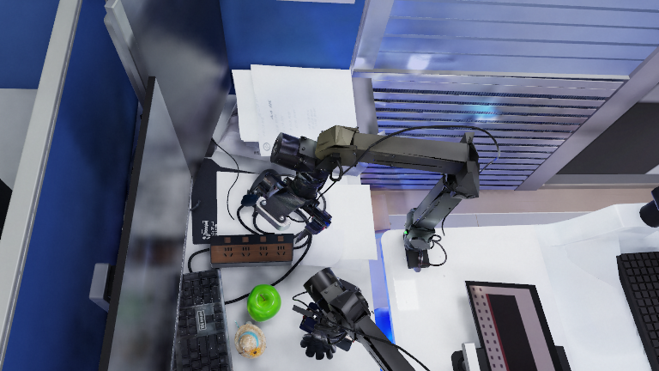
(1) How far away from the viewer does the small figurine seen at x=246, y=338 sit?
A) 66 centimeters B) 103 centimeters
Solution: B
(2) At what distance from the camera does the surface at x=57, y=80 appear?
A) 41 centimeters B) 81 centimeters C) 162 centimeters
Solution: B
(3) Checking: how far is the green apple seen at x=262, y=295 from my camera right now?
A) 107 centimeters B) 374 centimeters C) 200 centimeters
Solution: A
